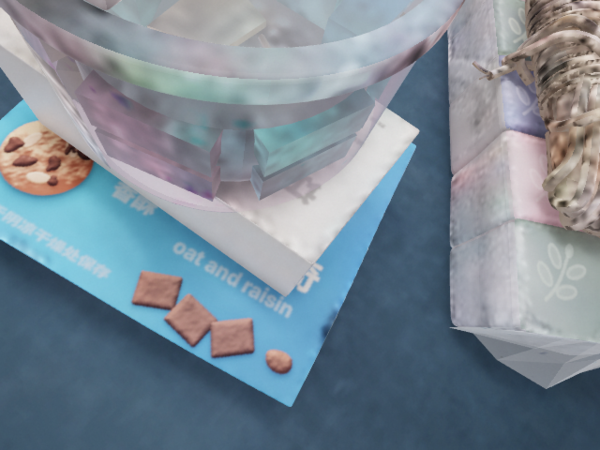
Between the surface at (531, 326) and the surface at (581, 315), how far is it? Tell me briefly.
It comes to 2.9 centimetres.
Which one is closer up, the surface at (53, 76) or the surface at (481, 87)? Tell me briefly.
The surface at (53, 76).
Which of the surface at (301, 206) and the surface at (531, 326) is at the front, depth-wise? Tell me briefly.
The surface at (301, 206), it seems.
